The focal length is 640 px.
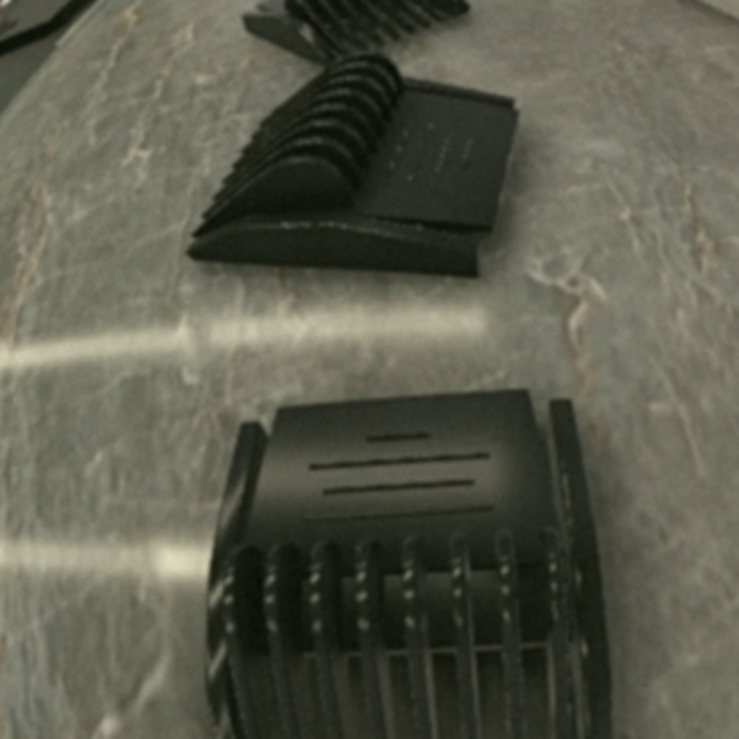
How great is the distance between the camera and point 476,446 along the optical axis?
0.07 m

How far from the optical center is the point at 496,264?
10.1 centimetres

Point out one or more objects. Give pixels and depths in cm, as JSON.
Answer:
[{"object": "black comb attachment", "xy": [439, 158], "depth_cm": 10.7}]

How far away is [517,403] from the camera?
0.257 feet

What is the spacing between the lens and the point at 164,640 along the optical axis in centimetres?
7.7

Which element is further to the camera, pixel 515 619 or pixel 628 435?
pixel 628 435

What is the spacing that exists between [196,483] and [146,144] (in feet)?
0.31

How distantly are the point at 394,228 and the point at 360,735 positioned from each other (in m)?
0.07

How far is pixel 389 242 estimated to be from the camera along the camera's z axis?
0.319 feet

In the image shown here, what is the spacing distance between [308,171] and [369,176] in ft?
0.04

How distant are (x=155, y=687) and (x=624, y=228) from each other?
10.1 centimetres

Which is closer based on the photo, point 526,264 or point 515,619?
point 515,619

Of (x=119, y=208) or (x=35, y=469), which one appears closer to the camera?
(x=35, y=469)

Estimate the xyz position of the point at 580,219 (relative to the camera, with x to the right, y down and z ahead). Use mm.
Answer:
(35, -27, 105)

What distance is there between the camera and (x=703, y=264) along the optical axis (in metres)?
0.10

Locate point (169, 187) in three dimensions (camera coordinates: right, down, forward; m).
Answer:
(-0.044, -0.040, 0.132)

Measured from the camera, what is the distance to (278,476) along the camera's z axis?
0.08 metres

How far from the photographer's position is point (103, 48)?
0.19 meters
